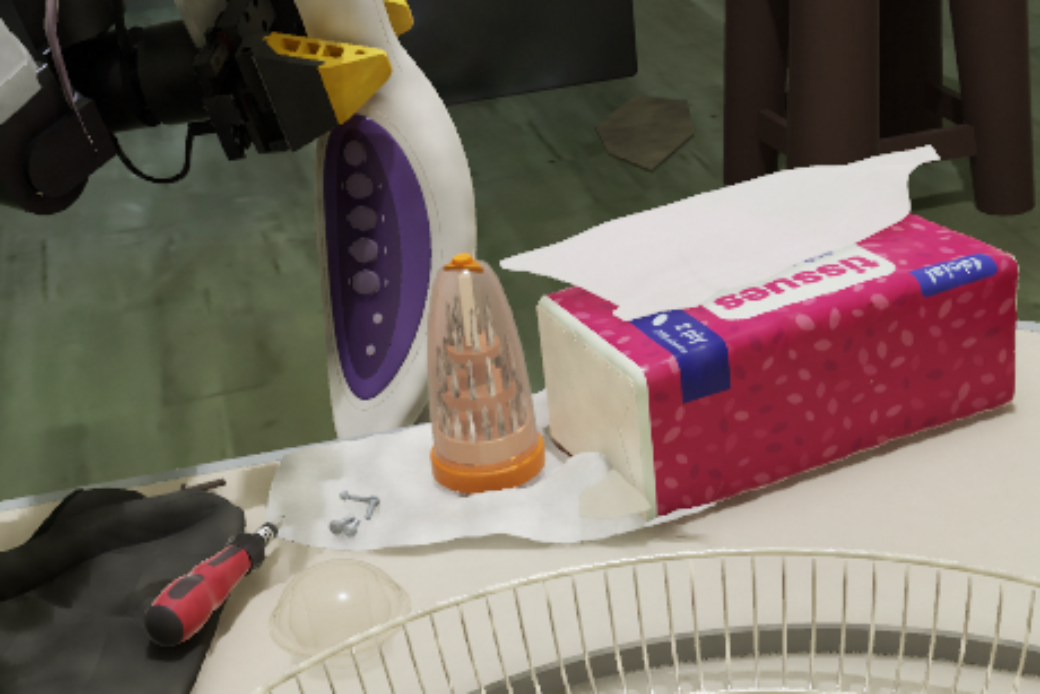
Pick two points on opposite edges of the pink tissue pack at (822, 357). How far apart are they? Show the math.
Physical span: about 22.1 cm
Opposite edges: (549, 417), (1017, 316)
Apparent span = sqrt((1017 - 549)^2 + (417 - 316)^2) = 479 px
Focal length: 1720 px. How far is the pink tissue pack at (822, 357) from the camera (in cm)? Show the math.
Distance = focal length * physical span / apparent span = 1720 * 22.1 / 479 = 79.4 cm
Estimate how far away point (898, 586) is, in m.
0.707
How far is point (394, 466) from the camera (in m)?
0.833
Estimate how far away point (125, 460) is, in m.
2.043
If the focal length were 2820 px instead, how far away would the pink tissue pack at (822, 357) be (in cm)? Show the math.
Distance = focal length * physical span / apparent span = 2820 * 22.1 / 479 = 130.1 cm
